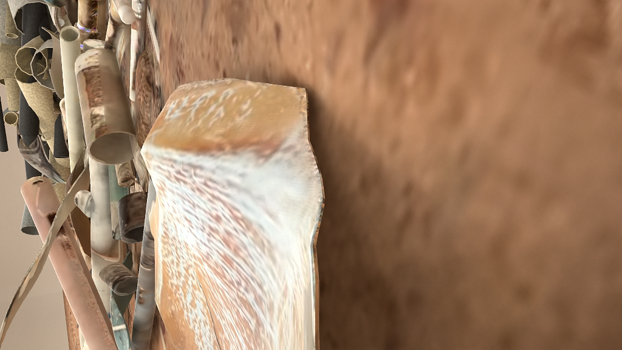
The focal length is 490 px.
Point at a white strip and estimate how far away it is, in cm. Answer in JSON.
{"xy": [136, 8], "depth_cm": 43.9}
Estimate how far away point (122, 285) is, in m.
0.520
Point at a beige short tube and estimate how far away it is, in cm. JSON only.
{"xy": [97, 104], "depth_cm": 50.2}
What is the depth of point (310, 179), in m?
0.151
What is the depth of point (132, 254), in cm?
58.4
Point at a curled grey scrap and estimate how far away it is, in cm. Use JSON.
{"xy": [36, 149], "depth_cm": 78.9}
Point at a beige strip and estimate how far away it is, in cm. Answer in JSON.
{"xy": [63, 212], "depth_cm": 62.7}
